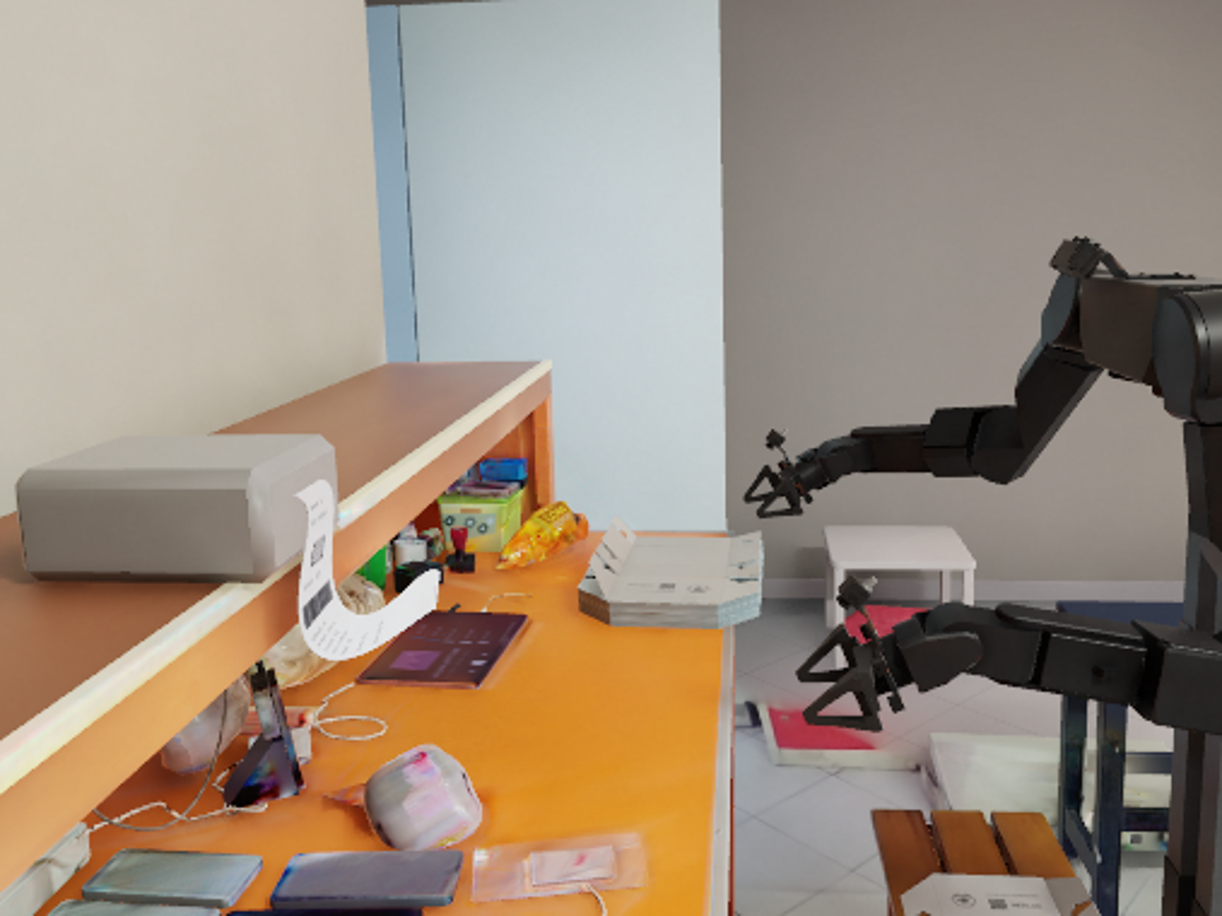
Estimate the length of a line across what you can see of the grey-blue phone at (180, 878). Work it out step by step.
True size ≈ 15.3 cm
Opposite edges: (94, 873), (250, 882)
Apparent size = √((250 - 94)² + (882 - 873)²) = 156 px
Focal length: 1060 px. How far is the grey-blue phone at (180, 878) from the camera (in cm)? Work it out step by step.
Distance = focal length × true size / apparent size = 1060 × 15.3 / 156 = 104.0 cm
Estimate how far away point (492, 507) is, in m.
1.954
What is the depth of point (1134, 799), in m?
2.601
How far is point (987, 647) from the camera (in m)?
1.113
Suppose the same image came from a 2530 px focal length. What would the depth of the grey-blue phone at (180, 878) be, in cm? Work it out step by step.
Distance = focal length × true size / apparent size = 2530 × 15.3 / 156 = 248.1 cm
